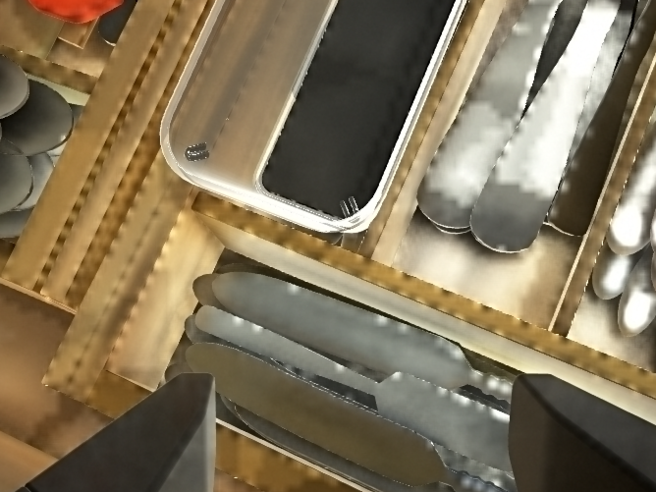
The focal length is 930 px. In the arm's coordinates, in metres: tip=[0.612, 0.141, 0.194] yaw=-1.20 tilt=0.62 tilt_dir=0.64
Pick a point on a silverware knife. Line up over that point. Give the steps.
Silverware knife: pixel (395, 450)
Going straight down, the gripper lands at: (423, 473)
Error right in the picture ~ -0.009 m
Error up in the picture ~ 0.007 m
Picture right, in the arm's axes = (cos(yaw), sin(yaw)) = (cos(-1.20), sin(-1.20)) = (0.362, -0.932)
Picture up, in the arm's axes = (-sin(yaw), cos(yaw)) = (0.932, 0.362)
Move = error right * picture right + error up * picture up = -0.009 * (0.362, -0.932) + 0.007 * (0.932, 0.362) = (0.003, 0.011) m
New position = tip + move = (0.612, 0.141) + (0.003, 0.011) = (0.615, 0.152) m
Distance to move = sqrt(0.003**2 + 0.011**2) = 0.011 m
Lined up already (within 0.02 m)? 0.011 < 0.02, so yes
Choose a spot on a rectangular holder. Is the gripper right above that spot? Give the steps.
Rectangular holder: pixel (300, 142)
Going straight down, the gripper lands at: (423, 473)
Error right in the picture ~ -0.040 m
Error up in the picture ~ 0.118 m
Picture right, in the arm's axes = (cos(yaw), sin(yaw)) = (cos(-1.20), sin(-1.20)) = (0.362, -0.932)
Picture up, in the arm's axes = (-sin(yaw), cos(yaw)) = (0.932, 0.362)
Move = error right * picture right + error up * picture up = -0.040 * (0.362, -0.932) + 0.118 * (0.932, 0.362) = (0.095, 0.080) m
New position = tip + move = (0.612, 0.141) + (0.095, 0.080) = (0.707, 0.221) m
Distance to move = sqrt(0.095**2 + 0.080**2) = 0.124 m
Lined up (within 0.02 m)? 0.124 >= 0.02, so no
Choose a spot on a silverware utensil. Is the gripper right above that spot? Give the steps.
Silverware utensil: pixel (552, 121)
Going straight down, the gripper lands at: (423, 473)
Error right in the picture ~ 0.052 m
Error up in the picture ~ 0.123 m
Picture right, in the arm's axes = (cos(yaw), sin(yaw)) = (cos(-1.20), sin(-1.20)) = (0.362, -0.932)
Picture up, in the arm's axes = (-sin(yaw), cos(yaw)) = (0.932, 0.362)
Move = error right * picture right + error up * picture up = 0.052 * (0.362, -0.932) + 0.123 * (0.932, 0.362) = (0.133, -0.004) m
New position = tip + move = (0.612, 0.141) + (0.133, -0.004) = (0.745, 0.137) m
Distance to move = sqrt(0.133**2 + (-0.004)**2) = 0.133 m
Lined up (within 0.02 m)? 0.133 >= 0.02, so no
